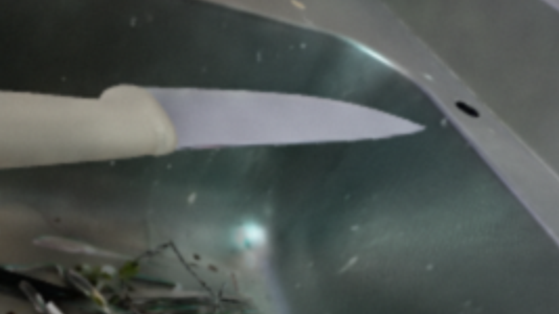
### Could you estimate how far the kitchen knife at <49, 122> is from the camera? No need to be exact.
Roughly 0.15 meters.

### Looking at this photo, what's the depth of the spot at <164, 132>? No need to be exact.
Roughly 0.18 meters.

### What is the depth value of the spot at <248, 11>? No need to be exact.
Roughly 0.52 meters.

